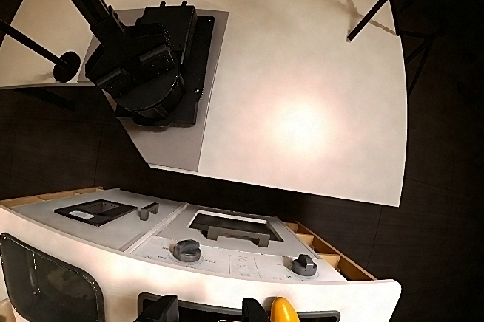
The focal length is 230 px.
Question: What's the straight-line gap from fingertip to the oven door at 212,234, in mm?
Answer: 256 mm

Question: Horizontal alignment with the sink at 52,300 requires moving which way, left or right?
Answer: left

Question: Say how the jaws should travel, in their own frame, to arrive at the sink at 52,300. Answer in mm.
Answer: left: 339 mm, then down: 129 mm, then forward: 158 mm

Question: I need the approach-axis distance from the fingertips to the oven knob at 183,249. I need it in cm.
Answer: 13.7 cm

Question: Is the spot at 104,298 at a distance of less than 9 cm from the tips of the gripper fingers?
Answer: no

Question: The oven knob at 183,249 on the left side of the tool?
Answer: yes

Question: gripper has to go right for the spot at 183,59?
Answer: no

